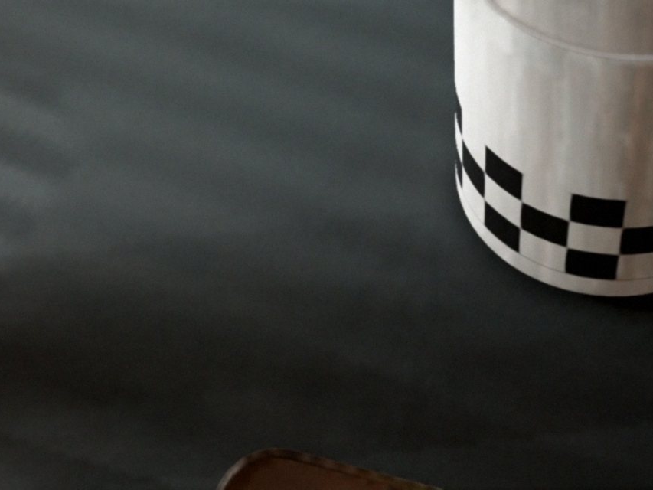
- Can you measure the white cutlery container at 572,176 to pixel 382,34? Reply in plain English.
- Somewhere around 16.5 cm.
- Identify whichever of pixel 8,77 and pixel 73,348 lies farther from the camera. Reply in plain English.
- I'd go with pixel 8,77.
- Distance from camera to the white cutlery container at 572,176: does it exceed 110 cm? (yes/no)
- No.
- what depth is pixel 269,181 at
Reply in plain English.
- I'd say 57.1 cm.
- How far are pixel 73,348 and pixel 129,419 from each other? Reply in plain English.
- The distance is about 3.7 cm.
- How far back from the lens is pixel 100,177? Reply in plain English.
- I'd estimate 57.8 cm.
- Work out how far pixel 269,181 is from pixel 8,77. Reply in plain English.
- It comes to 12.3 cm.
